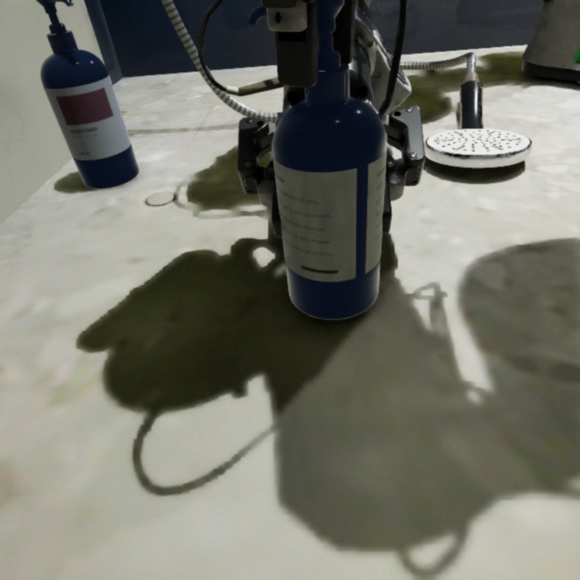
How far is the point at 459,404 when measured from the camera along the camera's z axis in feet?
0.853

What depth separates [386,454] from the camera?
24.0cm

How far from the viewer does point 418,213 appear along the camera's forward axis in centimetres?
43.3

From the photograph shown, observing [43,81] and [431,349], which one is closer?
[431,349]

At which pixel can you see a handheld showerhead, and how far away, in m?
[488,150], 0.459 m

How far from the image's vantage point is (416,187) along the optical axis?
476 millimetres

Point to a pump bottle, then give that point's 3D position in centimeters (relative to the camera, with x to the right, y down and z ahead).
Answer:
[317,201], at (1.7, -5.3, 26.1)

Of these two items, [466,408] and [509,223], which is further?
[509,223]

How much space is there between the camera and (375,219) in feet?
0.924

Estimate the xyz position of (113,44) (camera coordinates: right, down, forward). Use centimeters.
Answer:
(-39.5, -54.9, 97.2)

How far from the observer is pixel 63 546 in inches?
8.54

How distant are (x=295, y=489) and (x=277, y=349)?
0.333 feet

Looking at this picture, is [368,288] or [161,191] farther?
[161,191]

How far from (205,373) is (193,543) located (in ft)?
0.352

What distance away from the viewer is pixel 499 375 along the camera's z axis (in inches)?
10.77

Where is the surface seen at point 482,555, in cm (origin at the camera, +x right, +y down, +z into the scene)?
(8.8, 12.1, 19.8)

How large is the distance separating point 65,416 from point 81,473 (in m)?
0.047

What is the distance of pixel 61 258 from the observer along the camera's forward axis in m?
0.425

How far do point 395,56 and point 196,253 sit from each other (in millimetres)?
235
